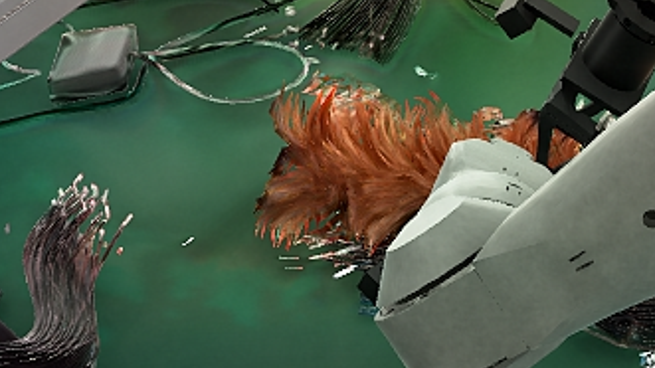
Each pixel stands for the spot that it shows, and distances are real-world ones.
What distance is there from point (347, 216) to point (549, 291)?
913 mm

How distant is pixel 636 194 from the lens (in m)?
1.783

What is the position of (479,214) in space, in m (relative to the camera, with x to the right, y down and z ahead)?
(0.092, 0.019, 1.877)

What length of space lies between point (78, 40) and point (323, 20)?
250 mm

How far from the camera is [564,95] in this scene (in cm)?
250.8

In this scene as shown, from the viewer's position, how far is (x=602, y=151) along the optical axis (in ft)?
5.927

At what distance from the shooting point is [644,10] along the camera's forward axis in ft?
8.237

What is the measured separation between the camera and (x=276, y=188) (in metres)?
2.796

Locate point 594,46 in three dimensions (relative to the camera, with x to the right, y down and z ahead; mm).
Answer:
(217, -112, 2514)

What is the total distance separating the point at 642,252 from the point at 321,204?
974 millimetres

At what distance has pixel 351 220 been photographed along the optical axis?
2720 millimetres

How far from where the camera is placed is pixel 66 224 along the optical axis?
2.807 metres

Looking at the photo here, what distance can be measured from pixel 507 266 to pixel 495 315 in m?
0.034

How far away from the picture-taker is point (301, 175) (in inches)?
109.27

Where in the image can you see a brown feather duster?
[351,181]
